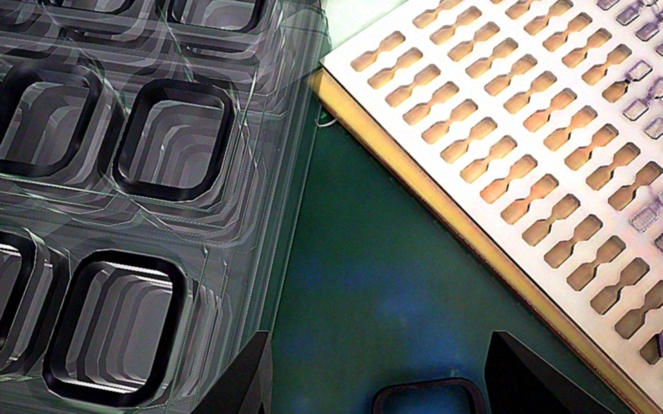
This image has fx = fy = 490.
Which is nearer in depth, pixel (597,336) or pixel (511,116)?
Closer: pixel (597,336)

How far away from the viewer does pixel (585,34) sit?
I'd say 281 millimeters.

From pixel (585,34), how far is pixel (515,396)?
approx 256 millimeters

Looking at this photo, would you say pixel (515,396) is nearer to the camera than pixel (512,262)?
Yep.

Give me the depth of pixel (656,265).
Depth: 237 millimeters.

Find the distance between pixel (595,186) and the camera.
It's 254 millimeters away.

